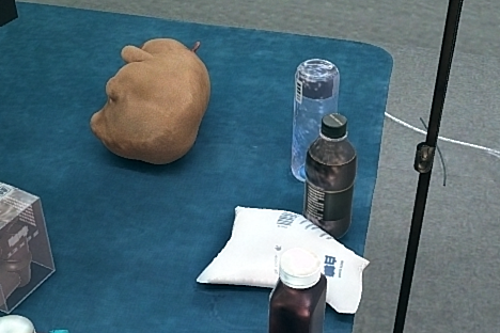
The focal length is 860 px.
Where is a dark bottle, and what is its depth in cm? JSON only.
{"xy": [331, 159], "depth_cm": 100.3}
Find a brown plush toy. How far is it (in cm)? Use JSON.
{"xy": [176, 99], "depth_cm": 110.5}
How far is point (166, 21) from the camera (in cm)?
147.6
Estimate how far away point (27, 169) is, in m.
1.16
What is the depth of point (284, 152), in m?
1.23
